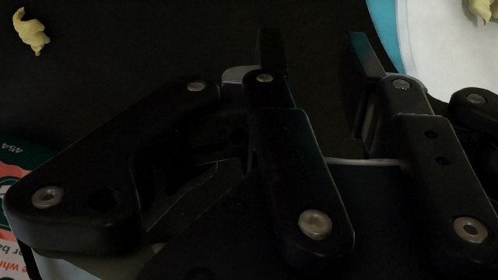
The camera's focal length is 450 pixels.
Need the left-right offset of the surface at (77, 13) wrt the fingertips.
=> Roughly 14.4 cm left.
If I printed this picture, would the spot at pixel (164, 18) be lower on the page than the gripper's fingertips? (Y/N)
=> N.
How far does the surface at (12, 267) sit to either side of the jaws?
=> Close to 17.4 cm left.
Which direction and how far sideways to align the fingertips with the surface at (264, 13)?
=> Estimate: 0.7 cm left.
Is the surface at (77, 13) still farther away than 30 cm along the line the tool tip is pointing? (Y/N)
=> N
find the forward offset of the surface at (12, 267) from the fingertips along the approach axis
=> The surface at (12, 267) is 4.1 cm ahead.
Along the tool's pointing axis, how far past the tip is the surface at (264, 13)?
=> 17.6 cm along the approach axis.
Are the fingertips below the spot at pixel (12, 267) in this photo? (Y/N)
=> N.
